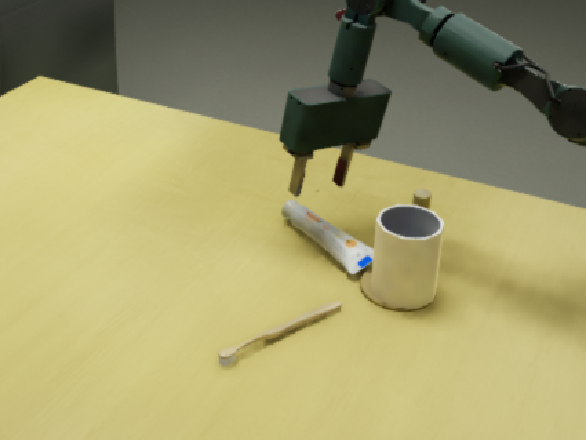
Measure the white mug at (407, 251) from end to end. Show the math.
Actual size ≈ 13.1 cm
Edge pixels: (403, 307), (411, 205)
Size in pixels = √((411 − 403)² + (307 − 205)²) = 102 px
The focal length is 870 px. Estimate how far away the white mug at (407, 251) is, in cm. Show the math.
Depth = focal length × actual size ÷ size in pixels = 870 × 13.1 ÷ 102 = 111.7 cm
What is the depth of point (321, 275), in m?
1.187
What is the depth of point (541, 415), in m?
0.951
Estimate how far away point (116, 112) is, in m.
1.661
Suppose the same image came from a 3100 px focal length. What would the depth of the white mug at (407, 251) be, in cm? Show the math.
Depth = focal length × actual size ÷ size in pixels = 3100 × 13.1 ÷ 102 = 398.1 cm
